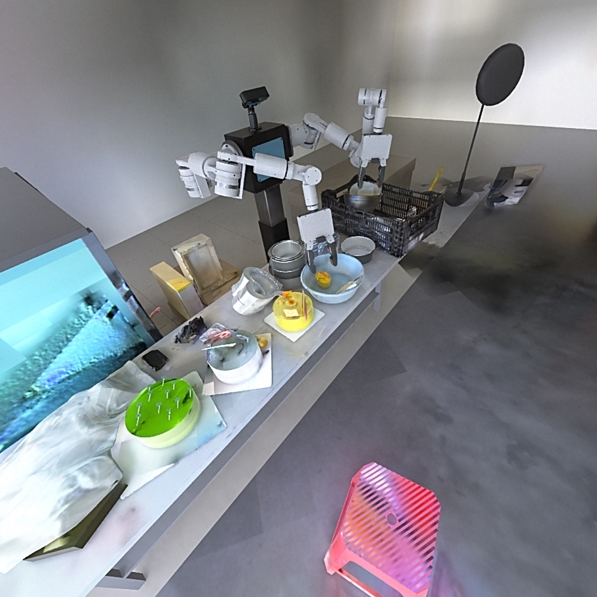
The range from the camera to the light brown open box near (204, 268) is 197 cm.
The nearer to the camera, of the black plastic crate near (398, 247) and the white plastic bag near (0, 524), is the white plastic bag.
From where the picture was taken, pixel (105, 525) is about 85 cm away.
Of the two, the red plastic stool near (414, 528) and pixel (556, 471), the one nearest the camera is the red plastic stool near (414, 528).
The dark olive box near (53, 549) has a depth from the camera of 79 cm.
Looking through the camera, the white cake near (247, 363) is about 106 cm away.
